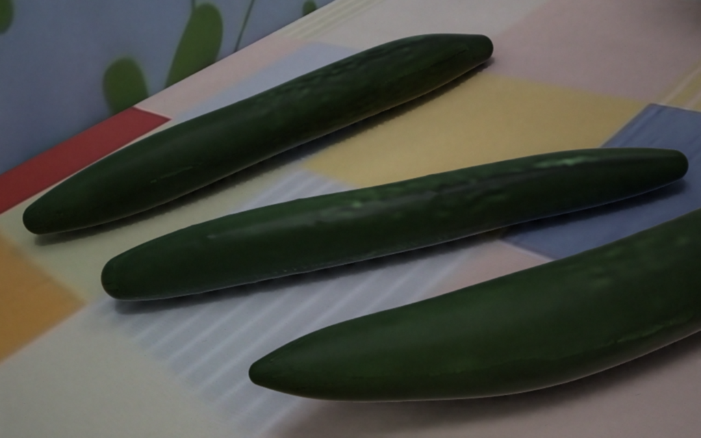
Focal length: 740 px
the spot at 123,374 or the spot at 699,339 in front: spot at 699,339
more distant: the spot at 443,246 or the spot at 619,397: spot at 443,246
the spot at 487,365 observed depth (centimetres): 24.4
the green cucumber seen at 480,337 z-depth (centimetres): 24.4
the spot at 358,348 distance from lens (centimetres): 24.7
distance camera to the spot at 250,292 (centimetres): 35.0
